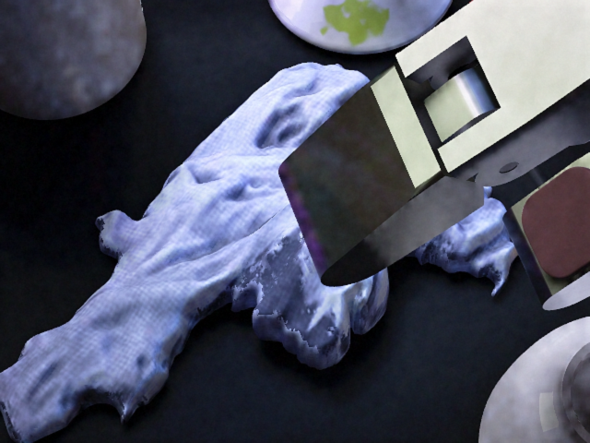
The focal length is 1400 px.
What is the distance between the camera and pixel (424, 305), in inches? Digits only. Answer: 23.0
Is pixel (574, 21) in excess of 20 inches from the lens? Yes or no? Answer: No.
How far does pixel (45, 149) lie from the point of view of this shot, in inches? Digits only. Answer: 24.7
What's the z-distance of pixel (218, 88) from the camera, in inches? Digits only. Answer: 25.1
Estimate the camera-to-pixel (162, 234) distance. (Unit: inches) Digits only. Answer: 23.1
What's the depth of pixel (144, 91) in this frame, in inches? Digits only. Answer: 25.2
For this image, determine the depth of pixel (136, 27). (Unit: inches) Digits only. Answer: 24.7
